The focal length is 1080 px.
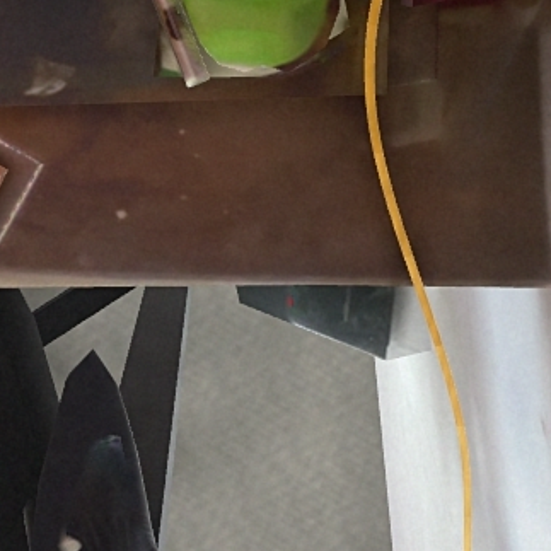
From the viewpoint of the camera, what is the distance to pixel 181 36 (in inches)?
13.37

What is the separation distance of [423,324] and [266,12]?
489 millimetres

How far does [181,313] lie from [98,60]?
2.076 feet

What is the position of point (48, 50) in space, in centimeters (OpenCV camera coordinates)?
(-7.5, -7.4, 35.0)

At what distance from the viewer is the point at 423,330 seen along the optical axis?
2.624 feet

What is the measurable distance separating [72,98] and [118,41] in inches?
0.96

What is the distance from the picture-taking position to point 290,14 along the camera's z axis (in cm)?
33.9

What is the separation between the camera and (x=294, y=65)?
1.132ft

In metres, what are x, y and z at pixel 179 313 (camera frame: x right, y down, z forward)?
(-0.086, 0.034, 0.975)

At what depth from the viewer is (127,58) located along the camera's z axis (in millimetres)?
352

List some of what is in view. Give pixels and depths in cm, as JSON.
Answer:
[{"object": "small tube", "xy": [183, 33], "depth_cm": 34.0}, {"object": "yellow cable", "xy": [374, 7], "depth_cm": 32.3}]

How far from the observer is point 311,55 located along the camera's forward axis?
0.346 metres

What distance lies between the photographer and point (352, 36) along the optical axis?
13.91 inches

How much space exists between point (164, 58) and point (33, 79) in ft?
0.147

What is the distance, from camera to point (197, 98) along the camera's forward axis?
0.356 m
